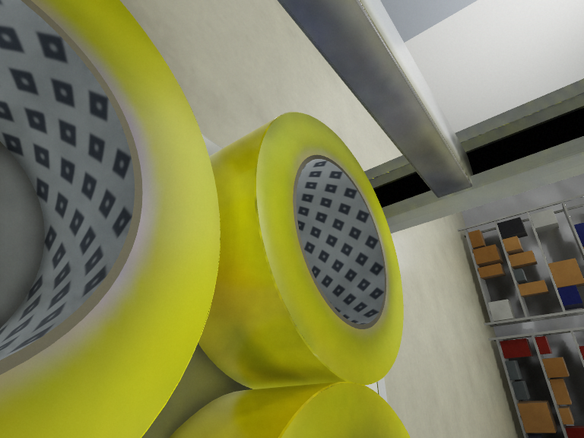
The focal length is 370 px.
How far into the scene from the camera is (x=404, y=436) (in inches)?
6.10

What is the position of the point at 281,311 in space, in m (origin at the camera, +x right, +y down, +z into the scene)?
(-0.003, 0.029, 0.118)

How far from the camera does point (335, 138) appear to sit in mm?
195

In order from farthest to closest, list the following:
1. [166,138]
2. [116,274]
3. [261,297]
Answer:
[261,297], [166,138], [116,274]

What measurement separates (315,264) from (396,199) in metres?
0.12

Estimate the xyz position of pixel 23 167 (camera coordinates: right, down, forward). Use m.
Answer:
(-0.080, -0.015, 0.111)

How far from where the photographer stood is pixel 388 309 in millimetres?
183

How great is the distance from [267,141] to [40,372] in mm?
100

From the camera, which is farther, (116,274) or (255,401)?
(255,401)

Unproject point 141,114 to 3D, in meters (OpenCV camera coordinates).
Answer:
(-0.038, -0.026, 0.093)

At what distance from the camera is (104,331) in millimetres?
70

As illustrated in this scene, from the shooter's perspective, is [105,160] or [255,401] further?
[255,401]

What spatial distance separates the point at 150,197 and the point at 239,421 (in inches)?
2.91

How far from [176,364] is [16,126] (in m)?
0.08

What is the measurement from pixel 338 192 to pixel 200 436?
0.13 m

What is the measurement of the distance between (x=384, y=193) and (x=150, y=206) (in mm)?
252

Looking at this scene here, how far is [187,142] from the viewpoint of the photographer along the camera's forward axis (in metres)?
0.10

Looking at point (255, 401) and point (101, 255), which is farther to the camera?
point (255, 401)

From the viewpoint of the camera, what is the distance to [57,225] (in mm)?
106

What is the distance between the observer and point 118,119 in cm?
8.8

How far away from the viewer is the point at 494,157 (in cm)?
26.6

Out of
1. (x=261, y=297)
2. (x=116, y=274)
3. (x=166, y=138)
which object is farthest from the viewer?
(x=261, y=297)

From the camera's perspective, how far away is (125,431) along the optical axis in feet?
0.22
